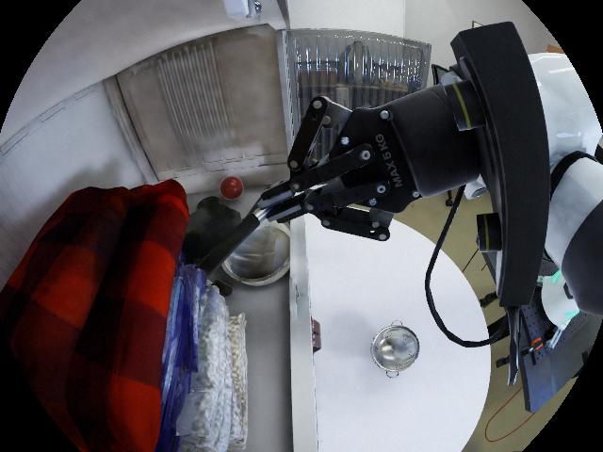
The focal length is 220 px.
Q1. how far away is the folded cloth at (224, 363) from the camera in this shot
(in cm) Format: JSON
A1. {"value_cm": 13.4}

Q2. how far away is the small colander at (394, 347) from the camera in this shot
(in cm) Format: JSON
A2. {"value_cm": 38.4}

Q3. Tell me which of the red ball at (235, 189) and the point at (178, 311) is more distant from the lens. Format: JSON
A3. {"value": "red ball at (235, 189)"}

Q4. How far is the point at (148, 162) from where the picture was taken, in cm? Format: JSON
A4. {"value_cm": 32.0}

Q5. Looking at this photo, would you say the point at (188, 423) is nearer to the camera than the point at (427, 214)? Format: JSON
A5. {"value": true}

